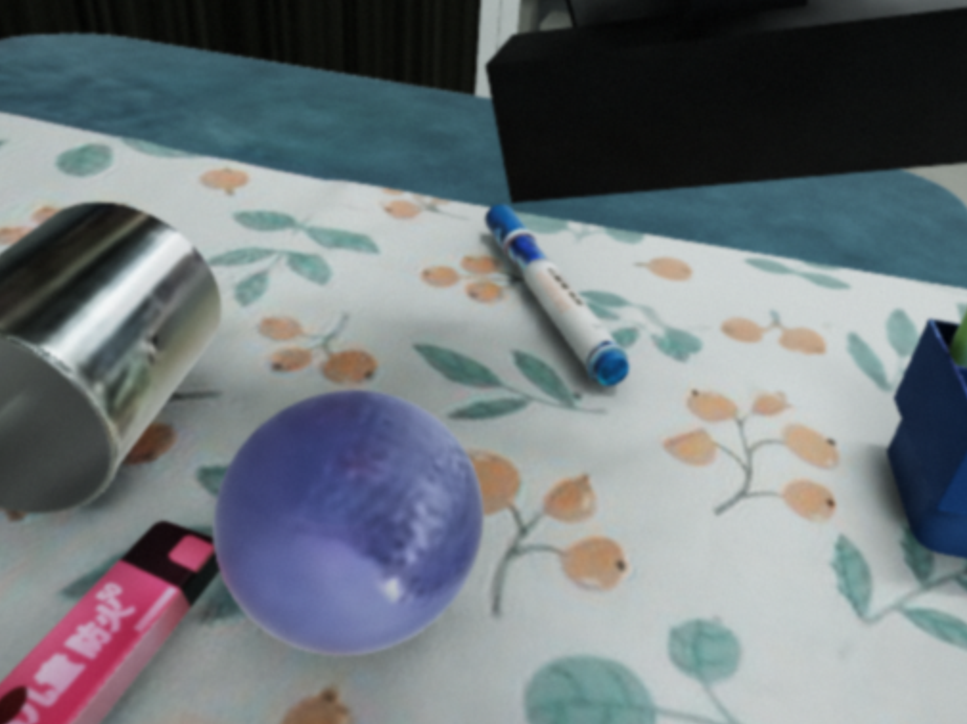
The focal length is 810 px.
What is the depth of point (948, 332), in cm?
28.7
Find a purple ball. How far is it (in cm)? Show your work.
Location: (309, 535)
Edge pixels: (212, 522), (483, 522)
Size in the image = 483 - 212 = 271 px
True size ≈ 6.2 cm
Depth = focal length · true size / size in the image = 810 · 6.2 / 271 = 18.5 cm
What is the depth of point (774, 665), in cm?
22.4
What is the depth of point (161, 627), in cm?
20.2
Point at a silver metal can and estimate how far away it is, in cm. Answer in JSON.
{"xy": [79, 372], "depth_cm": 20.9}
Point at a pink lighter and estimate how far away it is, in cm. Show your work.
Location: (89, 680)
Edge pixels: (58, 622), (126, 687)
Size in the image = √((126 - 58)² + (687 - 622)²) = 94 px
True size ≈ 2.3 cm
Depth = focal length · true size / size in the image = 810 · 2.3 / 94 = 19.8 cm
